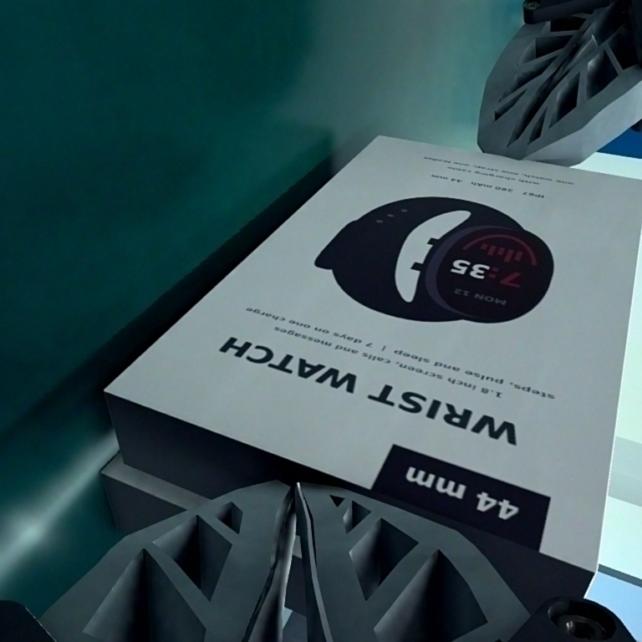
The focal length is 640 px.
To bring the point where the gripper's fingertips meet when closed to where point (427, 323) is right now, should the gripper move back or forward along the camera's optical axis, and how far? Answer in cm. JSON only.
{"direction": "forward", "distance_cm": 3.0}

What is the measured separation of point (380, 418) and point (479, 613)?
0.06m

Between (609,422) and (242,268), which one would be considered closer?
(609,422)

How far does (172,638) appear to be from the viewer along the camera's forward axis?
77mm

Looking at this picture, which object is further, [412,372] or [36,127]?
[412,372]

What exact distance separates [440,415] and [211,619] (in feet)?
0.23

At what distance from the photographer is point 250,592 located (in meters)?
0.07

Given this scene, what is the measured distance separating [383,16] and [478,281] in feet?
0.45

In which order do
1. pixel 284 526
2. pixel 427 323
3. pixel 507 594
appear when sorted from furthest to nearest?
pixel 427 323 > pixel 284 526 > pixel 507 594

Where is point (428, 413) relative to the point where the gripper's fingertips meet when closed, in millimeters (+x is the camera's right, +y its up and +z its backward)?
(26, 16, -6)

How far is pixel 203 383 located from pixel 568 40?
19.8cm

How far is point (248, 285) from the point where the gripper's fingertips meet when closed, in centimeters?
6.3

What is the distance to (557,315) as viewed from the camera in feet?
0.51

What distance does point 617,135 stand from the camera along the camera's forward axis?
240mm

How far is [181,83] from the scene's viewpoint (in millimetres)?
148

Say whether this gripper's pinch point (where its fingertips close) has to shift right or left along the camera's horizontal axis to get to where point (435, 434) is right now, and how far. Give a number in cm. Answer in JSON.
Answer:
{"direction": "right", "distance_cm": 2.7}

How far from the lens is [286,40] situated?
0.19 meters

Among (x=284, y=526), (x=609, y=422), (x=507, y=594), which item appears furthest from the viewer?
(x=609, y=422)

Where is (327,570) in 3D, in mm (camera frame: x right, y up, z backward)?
(1, -30, -77)

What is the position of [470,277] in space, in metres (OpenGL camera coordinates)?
(0.040, 0.012, -0.169)

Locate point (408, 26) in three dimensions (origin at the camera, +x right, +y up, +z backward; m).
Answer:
(0.038, 0.129, -0.279)

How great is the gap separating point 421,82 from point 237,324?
0.22 meters

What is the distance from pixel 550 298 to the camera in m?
0.16

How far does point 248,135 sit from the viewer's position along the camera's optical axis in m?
0.18

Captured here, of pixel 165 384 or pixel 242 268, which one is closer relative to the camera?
pixel 165 384

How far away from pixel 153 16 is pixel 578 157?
16.7 cm

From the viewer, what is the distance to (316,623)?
0.225ft
